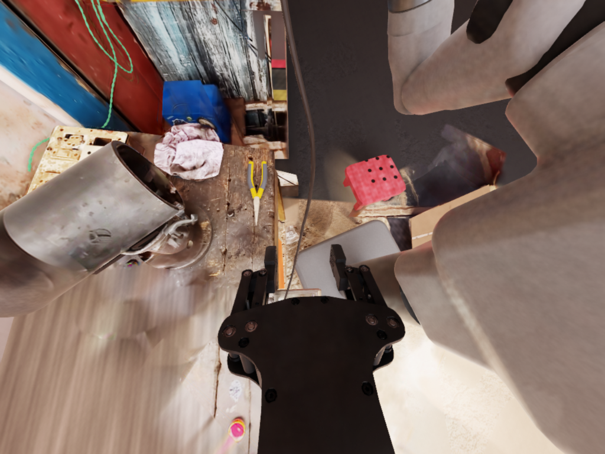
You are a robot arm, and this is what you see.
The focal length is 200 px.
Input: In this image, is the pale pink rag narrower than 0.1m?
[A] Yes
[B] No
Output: B
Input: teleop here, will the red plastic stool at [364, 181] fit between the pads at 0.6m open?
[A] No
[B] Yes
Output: B
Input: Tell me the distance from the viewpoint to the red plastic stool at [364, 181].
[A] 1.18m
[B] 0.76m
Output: A
